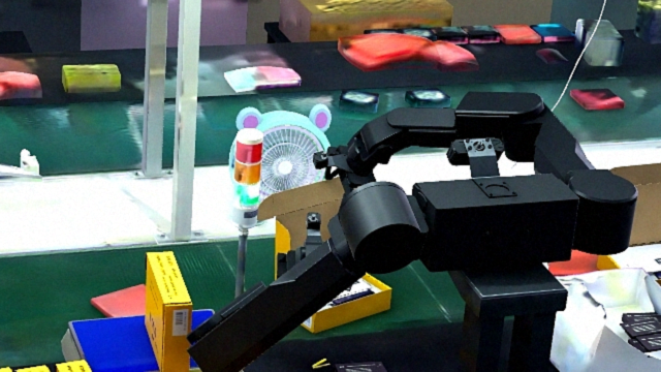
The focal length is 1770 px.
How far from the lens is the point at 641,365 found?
11.435 feet

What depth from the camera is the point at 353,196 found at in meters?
2.933

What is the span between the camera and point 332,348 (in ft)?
11.491

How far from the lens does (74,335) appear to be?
326.8 cm

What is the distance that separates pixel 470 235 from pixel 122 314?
0.906 meters

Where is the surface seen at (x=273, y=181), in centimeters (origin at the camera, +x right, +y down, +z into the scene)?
(-13.0, -1.1, 401.0)

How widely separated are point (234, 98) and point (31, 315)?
1300 mm

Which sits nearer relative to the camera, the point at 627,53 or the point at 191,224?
the point at 191,224

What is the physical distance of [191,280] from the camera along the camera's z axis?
12.221 ft

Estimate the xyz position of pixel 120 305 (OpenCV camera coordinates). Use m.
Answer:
(-0.425, 0.241, 3.577)

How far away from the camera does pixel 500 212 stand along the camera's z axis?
2.934 metres

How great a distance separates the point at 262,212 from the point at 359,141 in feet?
0.797

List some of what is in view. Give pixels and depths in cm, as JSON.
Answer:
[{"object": "yellow parcel", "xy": [171, 334], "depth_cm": 312.4}, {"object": "dark grey rectangles", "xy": [651, 315], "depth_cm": 361.0}]

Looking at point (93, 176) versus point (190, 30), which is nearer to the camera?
point (190, 30)

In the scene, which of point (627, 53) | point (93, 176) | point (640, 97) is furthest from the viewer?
point (627, 53)

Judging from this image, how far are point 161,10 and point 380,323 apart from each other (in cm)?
92.5

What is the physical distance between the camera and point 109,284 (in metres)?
3.681

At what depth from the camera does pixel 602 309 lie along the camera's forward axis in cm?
343.6
